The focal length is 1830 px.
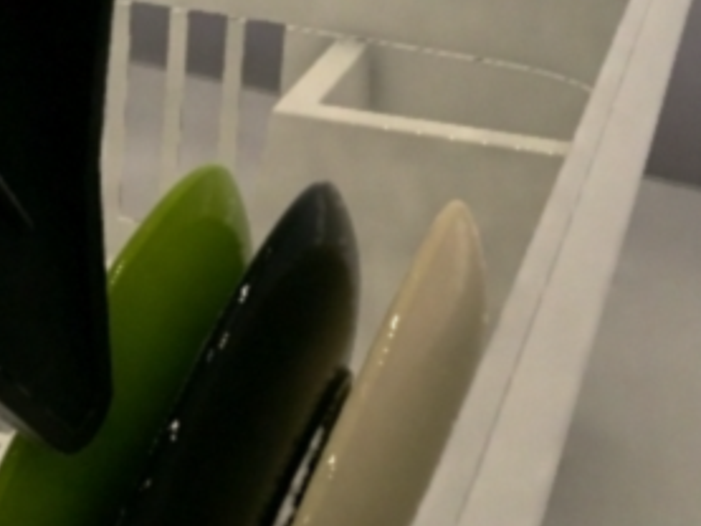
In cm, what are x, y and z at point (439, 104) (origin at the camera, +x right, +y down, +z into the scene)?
(2.9, -5.2, 60.2)

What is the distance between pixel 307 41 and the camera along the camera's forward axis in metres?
0.609

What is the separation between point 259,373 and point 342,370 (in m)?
0.050

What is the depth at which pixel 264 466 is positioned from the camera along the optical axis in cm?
30.9

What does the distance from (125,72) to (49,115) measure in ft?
1.213

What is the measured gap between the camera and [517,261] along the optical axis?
0.531 m

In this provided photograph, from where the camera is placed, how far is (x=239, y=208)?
0.360 m

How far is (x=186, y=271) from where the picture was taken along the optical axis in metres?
0.324

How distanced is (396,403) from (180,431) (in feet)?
0.113

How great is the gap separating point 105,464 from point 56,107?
0.068 meters

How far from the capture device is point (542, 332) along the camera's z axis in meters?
0.311

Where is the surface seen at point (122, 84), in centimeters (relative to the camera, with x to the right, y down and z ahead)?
(-7.8, -6.1, 63.2)

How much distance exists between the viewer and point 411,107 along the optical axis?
605 mm

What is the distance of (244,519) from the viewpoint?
306 mm

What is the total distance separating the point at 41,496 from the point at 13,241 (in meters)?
0.052

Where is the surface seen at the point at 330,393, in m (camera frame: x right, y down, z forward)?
(-0.004, 0.024, 0.339)

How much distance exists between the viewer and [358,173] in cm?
53.5

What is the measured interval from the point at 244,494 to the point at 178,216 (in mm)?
53
